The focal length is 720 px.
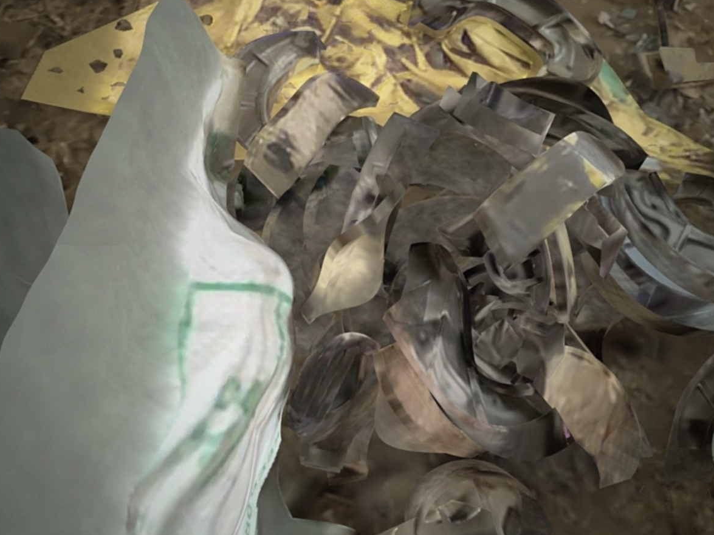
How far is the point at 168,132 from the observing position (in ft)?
1.288

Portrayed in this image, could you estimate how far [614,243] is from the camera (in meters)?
0.357

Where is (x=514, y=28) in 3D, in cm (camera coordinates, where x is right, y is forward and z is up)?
(13.3, 60.6, 20.2)

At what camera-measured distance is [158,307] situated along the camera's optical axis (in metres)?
0.343

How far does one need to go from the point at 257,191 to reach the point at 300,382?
7.21 inches

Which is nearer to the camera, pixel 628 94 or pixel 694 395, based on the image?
pixel 694 395

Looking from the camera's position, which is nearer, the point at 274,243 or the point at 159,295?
the point at 159,295

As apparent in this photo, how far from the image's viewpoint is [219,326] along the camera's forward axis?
335 millimetres

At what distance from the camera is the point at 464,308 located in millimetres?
381

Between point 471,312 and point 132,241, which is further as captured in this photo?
point 471,312

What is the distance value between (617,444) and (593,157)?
15.5cm

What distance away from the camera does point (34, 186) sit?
40.0 centimetres

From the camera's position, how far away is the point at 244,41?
2.024ft

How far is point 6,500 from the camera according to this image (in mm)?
282

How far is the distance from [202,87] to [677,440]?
360 mm

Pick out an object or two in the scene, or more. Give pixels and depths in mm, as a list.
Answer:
- elongated scrap (366,227): 321 mm

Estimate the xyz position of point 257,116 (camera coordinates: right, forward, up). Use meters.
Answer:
(-0.077, 0.563, 0.118)

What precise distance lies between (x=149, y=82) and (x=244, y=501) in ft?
0.715
